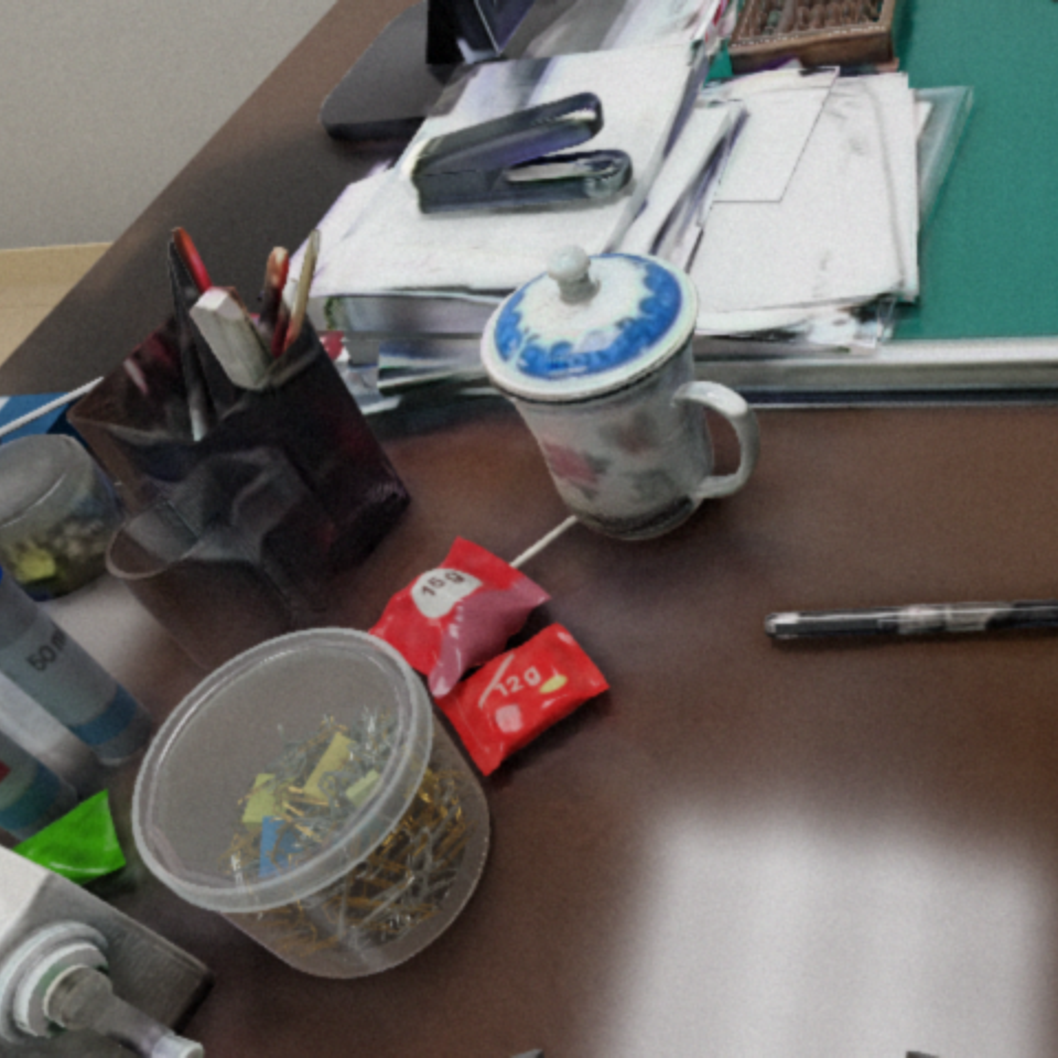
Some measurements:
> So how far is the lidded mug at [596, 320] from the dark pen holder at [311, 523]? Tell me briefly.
That's roughly 16.6 cm.
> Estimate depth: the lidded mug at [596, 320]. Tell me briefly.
Close to 40.7 cm.
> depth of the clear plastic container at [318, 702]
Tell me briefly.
I'd say 36.0 cm.
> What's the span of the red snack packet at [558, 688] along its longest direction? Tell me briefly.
I make the red snack packet at [558, 688] about 5.7 cm.
